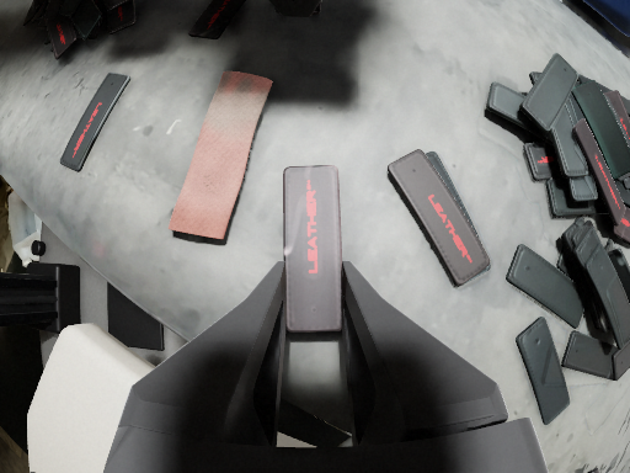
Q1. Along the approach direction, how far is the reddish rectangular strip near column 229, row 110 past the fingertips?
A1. Approximately 6.4 cm.

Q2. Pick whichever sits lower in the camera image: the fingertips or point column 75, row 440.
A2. In the camera image, point column 75, row 440 appears lower than the fingertips.

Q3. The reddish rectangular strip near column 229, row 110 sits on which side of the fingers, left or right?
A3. It's left for the reddish rectangular strip near column 229, row 110.

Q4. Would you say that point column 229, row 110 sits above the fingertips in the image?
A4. Yes.

